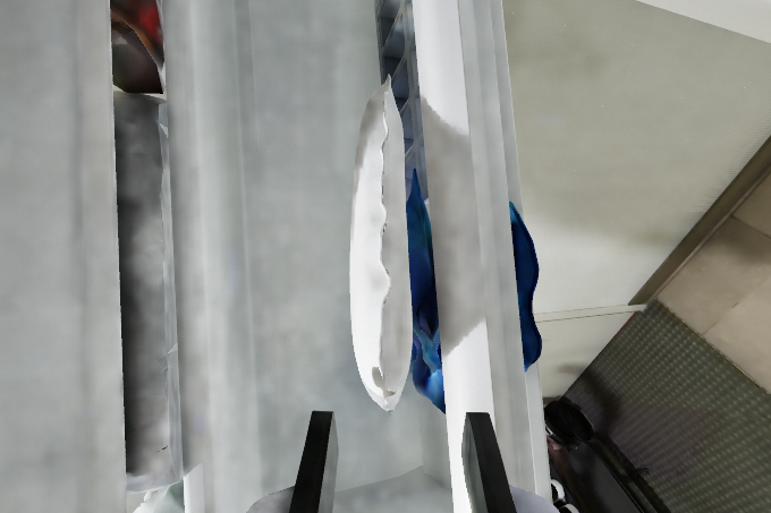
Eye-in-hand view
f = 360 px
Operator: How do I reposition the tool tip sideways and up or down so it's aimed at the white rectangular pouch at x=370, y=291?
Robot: left by 0.011 m; up by 0.037 m
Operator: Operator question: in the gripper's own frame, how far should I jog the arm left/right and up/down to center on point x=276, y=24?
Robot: left by 0.098 m; up by 0.151 m
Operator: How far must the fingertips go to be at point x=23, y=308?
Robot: 0.124 m
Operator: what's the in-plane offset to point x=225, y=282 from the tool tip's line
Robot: left by 0.093 m; up by 0.011 m
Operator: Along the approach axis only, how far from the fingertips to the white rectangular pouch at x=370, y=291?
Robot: 0.030 m
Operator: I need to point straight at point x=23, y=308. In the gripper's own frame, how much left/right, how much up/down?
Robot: left by 0.116 m; up by 0.042 m
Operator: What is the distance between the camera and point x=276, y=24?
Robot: 0.298 m
